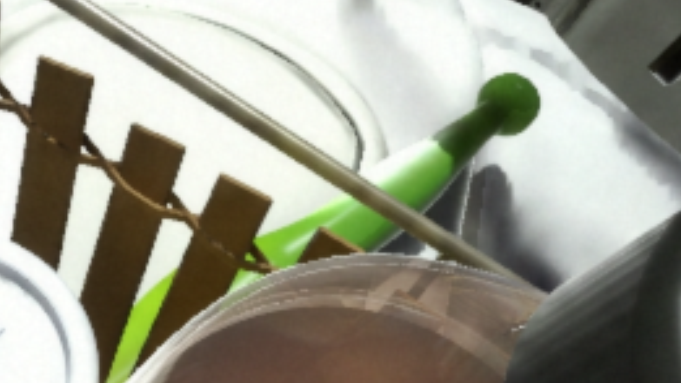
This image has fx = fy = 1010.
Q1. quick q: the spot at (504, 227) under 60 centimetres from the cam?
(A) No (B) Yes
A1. (B)

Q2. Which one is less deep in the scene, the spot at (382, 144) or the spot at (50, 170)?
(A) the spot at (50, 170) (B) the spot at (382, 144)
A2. (A)

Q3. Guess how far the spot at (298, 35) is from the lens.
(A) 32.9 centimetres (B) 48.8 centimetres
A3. (A)

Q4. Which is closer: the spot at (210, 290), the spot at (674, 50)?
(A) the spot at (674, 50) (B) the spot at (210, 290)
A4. (B)

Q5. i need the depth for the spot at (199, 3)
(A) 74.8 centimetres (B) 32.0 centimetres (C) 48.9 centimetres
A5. (B)

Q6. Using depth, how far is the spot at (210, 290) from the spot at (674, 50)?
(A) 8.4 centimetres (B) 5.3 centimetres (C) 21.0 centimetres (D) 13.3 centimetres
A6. (D)

